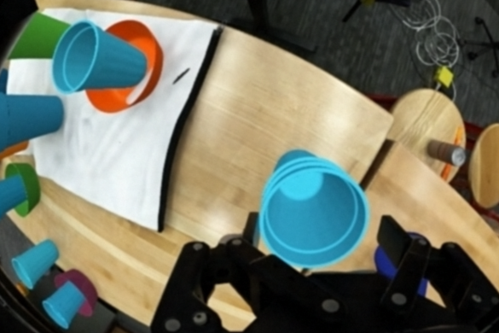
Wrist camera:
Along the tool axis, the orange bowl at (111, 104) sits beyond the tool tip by 4.0 inches.
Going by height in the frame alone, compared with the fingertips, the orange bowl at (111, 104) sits higher.
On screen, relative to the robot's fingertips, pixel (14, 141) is higher.
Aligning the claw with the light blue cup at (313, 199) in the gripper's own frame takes 0.3 inches to the right and 0.8 inches down.
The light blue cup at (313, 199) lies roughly 3.6 inches from the fingertips.
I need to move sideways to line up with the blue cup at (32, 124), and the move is 15.5 inches to the left.
